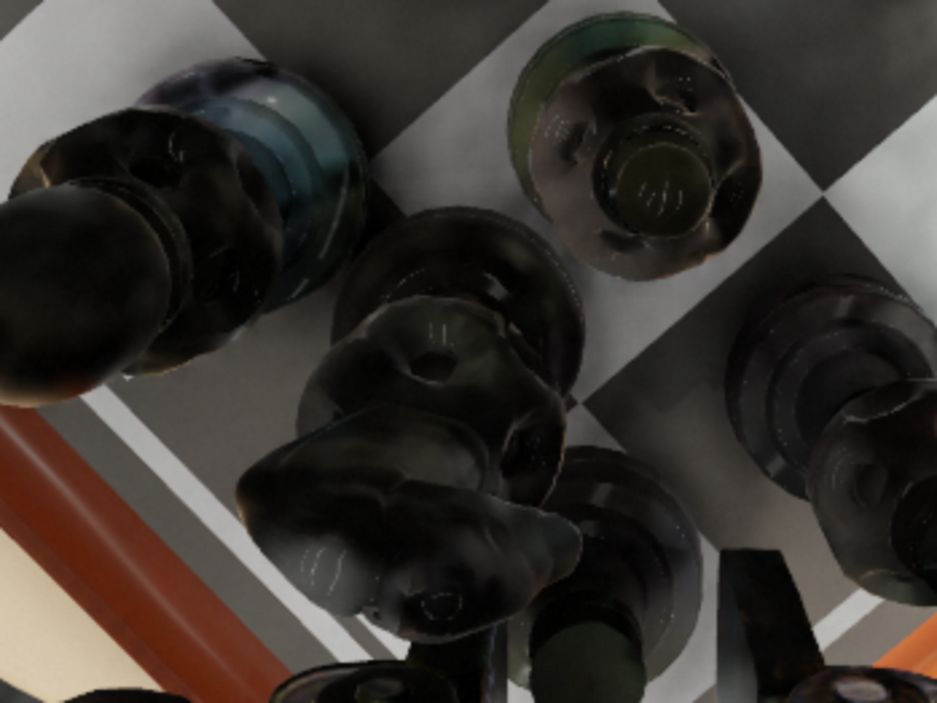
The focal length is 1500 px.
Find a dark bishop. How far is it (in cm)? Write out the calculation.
Location: (200, 248)
Endpoints: (79, 126), (203, 353)
Size in pixels = sqrt((203 - 79)^2 + (353 - 126)^2) = 259 px
Real size: about 2.2 cm
Depth = focal length * real size / size in pixels = 1500 * 2.2 / 259 = 12.7 cm
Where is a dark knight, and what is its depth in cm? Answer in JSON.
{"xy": [420, 382], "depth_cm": 13.1}
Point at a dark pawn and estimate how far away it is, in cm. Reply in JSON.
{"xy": [887, 441], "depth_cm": 13.7}
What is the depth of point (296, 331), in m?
0.185
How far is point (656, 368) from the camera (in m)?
0.187
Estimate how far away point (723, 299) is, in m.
0.186
